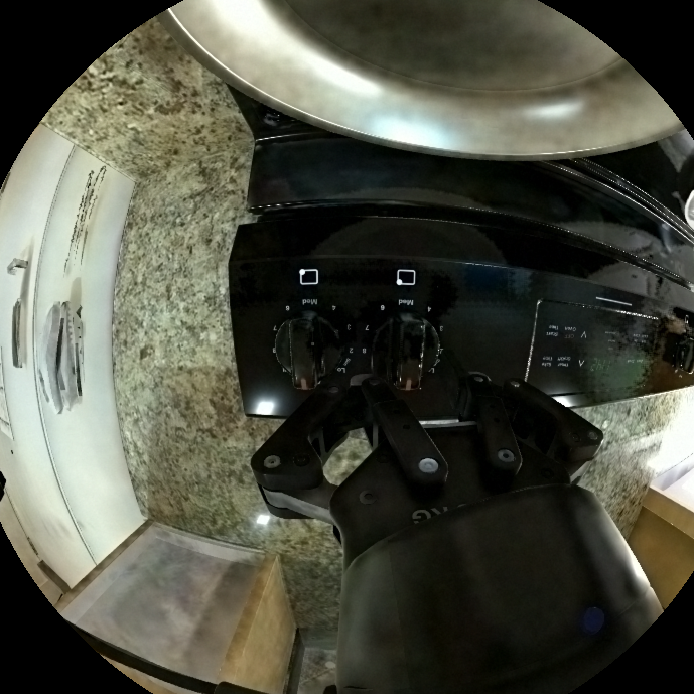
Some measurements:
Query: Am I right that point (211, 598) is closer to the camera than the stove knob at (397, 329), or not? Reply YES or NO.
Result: NO
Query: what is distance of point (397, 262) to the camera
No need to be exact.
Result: 0.19 metres
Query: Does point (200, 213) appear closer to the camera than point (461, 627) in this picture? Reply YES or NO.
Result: NO
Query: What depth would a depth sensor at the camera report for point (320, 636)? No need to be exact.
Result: 0.32 metres
